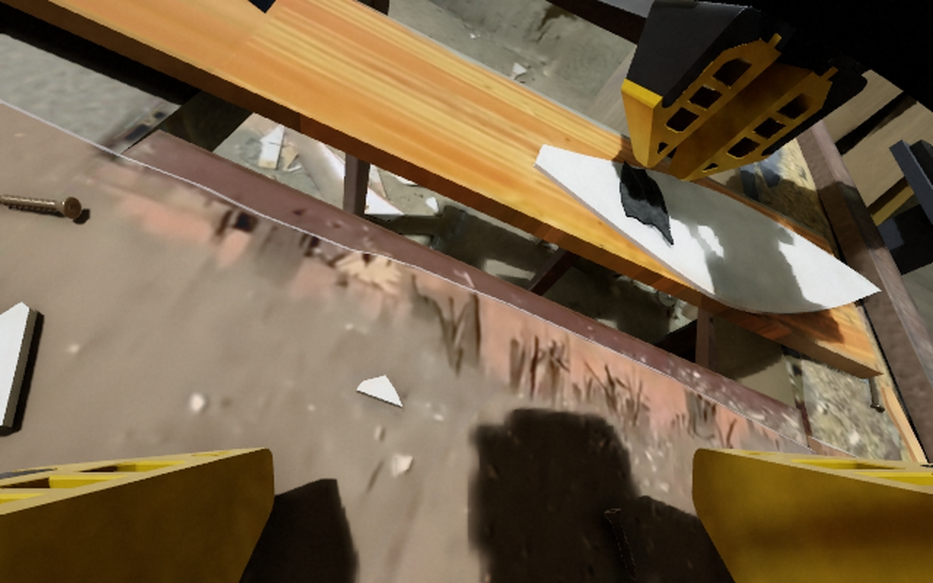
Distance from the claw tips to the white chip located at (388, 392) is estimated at 5.0 cm.
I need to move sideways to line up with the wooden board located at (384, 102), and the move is 4.3 cm left.
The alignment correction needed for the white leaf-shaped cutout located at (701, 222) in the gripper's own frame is 13.2 cm right and 6.7 cm up.
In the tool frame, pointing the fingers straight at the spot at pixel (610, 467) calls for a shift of 5.0 cm right and 3.1 cm down.
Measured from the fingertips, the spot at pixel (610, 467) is 7.9 cm away.
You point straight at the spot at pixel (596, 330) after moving 5.9 cm right and 1.3 cm up.
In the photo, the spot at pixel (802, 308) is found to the right of the gripper.
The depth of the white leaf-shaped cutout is 21.6 cm.
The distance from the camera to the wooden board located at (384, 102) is 17.9 cm.
